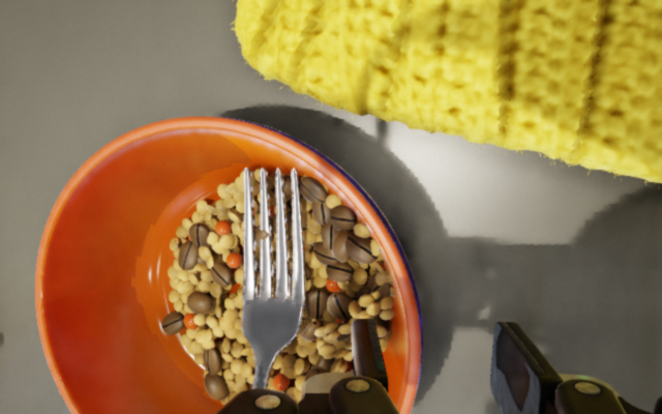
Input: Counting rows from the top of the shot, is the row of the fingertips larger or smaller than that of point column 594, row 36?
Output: larger
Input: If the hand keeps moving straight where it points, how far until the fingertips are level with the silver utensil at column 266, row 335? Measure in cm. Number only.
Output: 4.5
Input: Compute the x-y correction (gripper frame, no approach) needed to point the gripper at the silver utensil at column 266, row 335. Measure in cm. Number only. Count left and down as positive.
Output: (5.3, 1.4)
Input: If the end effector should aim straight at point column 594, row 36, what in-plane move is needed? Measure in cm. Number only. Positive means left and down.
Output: (-4.9, -9.0)
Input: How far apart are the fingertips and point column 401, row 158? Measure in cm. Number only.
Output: 7.7
